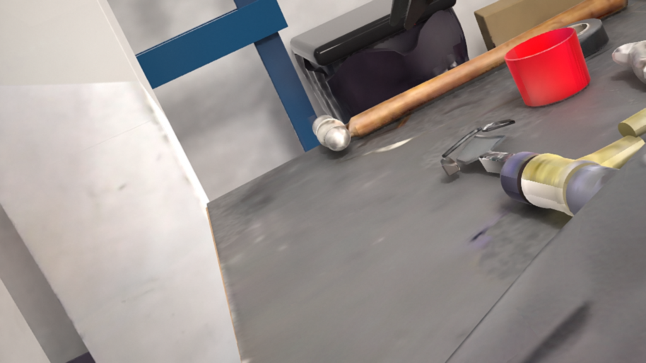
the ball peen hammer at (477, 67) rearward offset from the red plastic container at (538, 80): 0.15 meters
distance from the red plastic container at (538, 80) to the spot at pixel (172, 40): 1.84 meters
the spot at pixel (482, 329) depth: 0.33 meters
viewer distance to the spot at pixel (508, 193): 0.52 meters
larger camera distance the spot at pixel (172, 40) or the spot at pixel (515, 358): the spot at pixel (172, 40)
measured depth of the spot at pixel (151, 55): 2.37 meters
